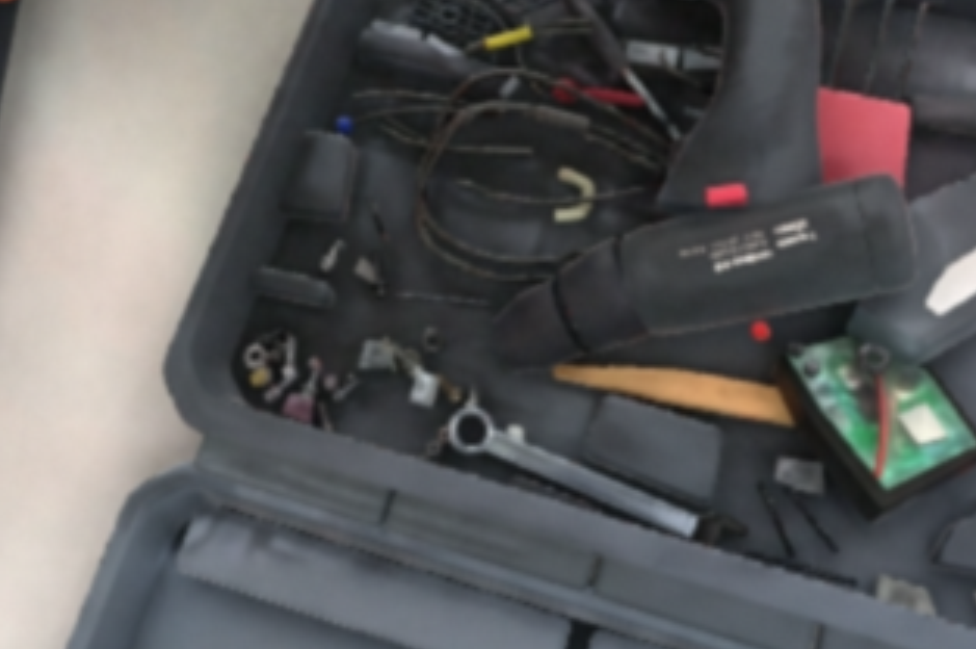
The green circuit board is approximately 64 mm in width.
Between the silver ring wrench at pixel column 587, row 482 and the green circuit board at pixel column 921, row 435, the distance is 142 mm.
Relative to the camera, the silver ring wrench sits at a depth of 526 mm.
